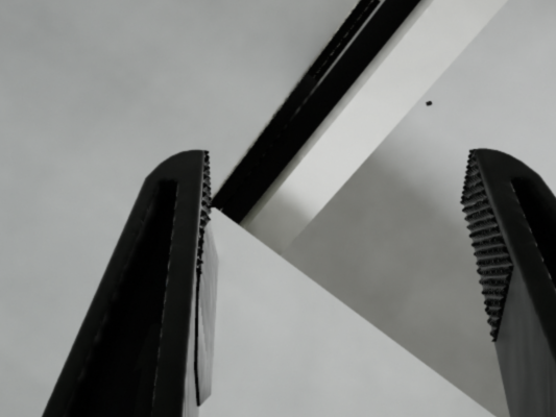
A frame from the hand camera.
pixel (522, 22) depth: 0.426 m
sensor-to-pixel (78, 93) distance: 0.328 m
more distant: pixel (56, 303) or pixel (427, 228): pixel (427, 228)
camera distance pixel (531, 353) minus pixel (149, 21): -0.268 m
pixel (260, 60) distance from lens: 0.393 m
